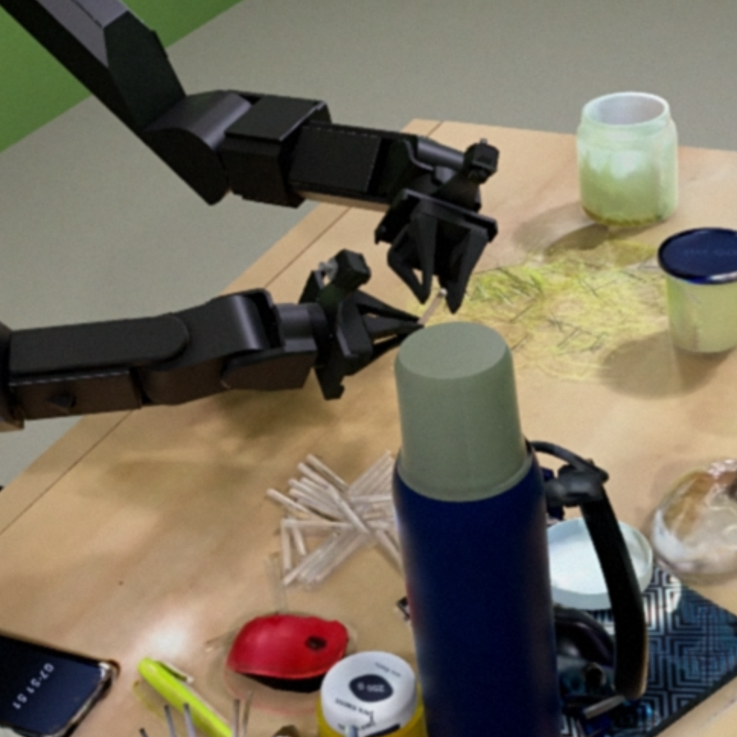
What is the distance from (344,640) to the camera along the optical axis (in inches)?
45.31

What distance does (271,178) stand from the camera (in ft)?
4.96

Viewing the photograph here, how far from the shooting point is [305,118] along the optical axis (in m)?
1.52

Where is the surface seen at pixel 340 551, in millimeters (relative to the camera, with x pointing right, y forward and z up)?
(-24, 1263, -159)

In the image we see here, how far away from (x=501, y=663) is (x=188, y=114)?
0.82 meters

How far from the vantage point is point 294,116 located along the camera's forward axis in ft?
4.99

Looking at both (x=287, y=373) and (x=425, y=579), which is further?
(x=287, y=373)

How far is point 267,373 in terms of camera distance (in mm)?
1232

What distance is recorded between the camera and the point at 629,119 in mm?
1739

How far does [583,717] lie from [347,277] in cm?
40.3

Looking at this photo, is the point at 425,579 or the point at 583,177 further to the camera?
the point at 583,177

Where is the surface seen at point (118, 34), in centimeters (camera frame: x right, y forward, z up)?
(-27.2, 155.0, 36.3)

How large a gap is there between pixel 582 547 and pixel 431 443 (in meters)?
0.40

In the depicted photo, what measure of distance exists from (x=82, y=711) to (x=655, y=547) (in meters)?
0.48

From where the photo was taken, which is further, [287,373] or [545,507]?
[287,373]

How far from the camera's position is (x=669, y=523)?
1.22m

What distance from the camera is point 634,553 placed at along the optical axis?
120.9cm
